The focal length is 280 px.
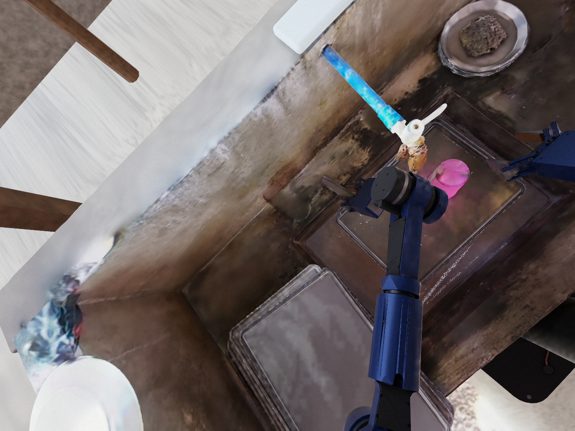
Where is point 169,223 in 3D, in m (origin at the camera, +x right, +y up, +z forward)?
(-0.254, -0.017, 0.603)

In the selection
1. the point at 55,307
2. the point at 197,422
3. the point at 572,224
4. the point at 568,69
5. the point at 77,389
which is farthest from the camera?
the point at 568,69

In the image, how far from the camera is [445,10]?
746 mm

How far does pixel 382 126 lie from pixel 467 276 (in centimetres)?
50.7

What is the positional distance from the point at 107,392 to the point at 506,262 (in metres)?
0.902

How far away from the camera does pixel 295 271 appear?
33.18 inches

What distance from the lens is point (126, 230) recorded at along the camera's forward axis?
0.538 metres

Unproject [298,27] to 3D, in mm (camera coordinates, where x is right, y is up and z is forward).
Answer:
(20, 329, 491)

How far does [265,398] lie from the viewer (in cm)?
76.2

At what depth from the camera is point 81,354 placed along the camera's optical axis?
0.520m

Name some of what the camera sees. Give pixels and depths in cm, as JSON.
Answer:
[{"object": "dark brown sink surround", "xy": [545, 228], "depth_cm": 69.8}, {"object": "flat grey-brown strip", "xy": [344, 191], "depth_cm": 80.2}, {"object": "rectangular tray", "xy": [269, 406], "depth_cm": 75.6}, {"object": "blue pipe", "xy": [397, 120], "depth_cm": 47.9}]

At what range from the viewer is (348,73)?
1.659 feet

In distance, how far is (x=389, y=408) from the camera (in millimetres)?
323

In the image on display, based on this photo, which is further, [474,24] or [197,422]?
[474,24]

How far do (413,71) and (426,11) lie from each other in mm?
173

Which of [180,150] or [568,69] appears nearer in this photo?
[180,150]

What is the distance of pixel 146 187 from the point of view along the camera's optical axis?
0.544 m

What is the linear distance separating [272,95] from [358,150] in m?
0.403
